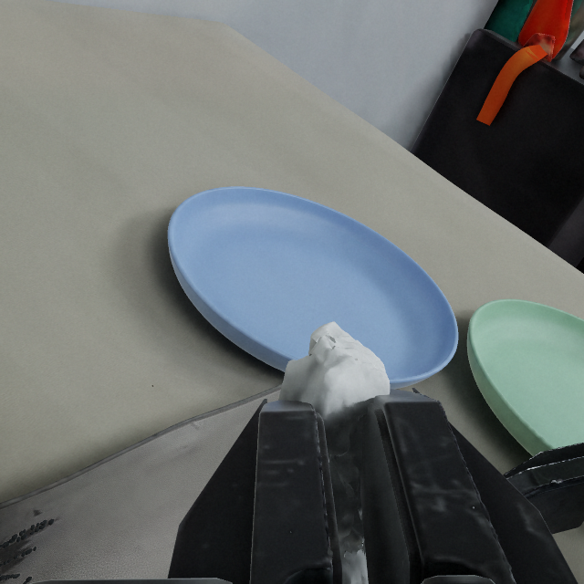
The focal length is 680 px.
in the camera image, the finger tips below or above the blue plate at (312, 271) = below
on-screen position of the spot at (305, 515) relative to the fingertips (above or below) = below
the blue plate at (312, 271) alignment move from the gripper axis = right by 0.7 cm, down by 8.0 cm
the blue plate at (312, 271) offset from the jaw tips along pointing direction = 35.0 cm
